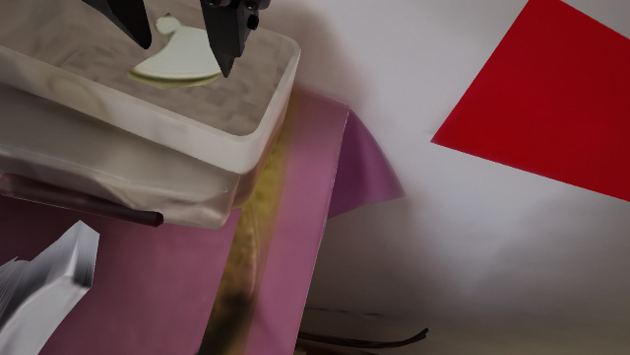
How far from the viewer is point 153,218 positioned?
0.572 ft

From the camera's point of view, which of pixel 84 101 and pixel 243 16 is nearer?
pixel 243 16

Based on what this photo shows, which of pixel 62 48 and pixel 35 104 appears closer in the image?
pixel 35 104

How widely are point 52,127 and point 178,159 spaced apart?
0.172 feet

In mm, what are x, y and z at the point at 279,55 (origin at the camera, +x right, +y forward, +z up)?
(-19, 201, 65)

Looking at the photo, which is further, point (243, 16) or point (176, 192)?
point (176, 192)

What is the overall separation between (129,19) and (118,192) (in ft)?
0.240

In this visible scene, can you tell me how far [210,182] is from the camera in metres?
0.162

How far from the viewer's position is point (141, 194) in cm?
16.2

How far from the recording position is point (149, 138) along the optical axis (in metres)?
0.165

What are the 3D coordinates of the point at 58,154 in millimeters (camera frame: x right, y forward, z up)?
(-105, 153, 9)

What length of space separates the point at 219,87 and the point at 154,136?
0.254 feet

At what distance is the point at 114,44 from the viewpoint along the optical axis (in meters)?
0.220

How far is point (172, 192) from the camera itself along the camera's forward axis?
16.1 centimetres

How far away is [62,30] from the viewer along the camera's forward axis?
209 mm

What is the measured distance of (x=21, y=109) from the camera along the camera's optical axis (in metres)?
0.157

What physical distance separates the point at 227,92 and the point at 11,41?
10.6 centimetres

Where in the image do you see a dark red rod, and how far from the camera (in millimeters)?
[147, 218], 174 millimeters
